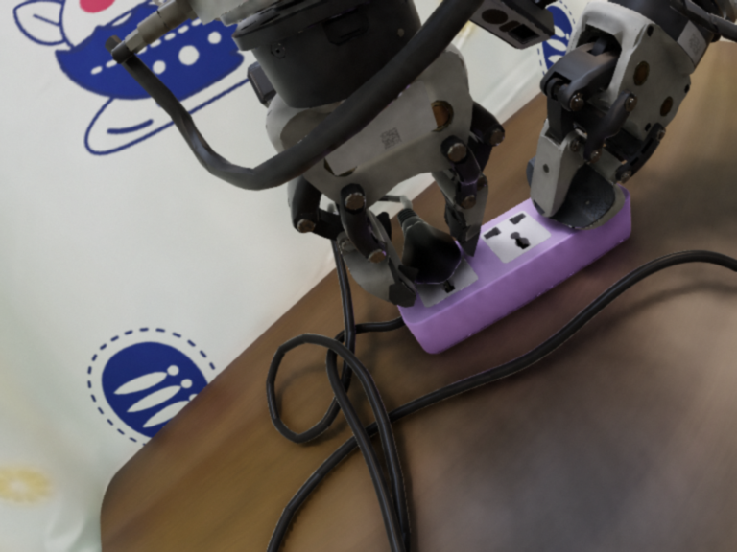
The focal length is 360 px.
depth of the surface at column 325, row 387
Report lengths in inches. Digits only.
9.2
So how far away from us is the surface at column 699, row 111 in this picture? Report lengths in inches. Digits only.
8.5
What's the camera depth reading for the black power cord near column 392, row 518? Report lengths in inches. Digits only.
5.1
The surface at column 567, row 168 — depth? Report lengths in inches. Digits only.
6.1
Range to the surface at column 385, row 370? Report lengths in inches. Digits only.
8.6
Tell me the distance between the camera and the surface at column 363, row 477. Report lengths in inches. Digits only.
6.8
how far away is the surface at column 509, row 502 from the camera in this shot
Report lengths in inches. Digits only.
5.1
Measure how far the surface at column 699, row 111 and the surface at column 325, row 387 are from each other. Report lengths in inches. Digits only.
16.6
